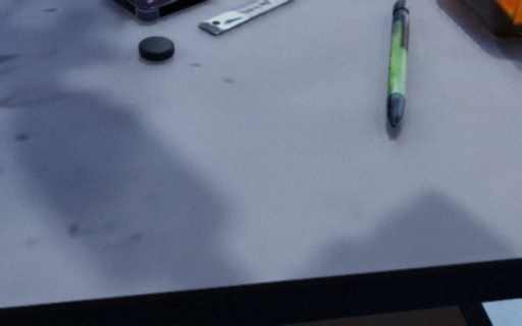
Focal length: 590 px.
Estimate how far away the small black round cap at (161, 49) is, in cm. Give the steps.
Real span ≈ 2.3 cm
Opposite edges: (138, 49), (174, 49)
Apparent span = 174 − 138 = 36 px
Distance from the camera = focal length × real span ÷ apparent span = 590 × 2.3 ÷ 36 = 37.7 cm
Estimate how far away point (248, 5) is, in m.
0.44
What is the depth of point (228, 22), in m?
0.42
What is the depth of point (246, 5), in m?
0.44
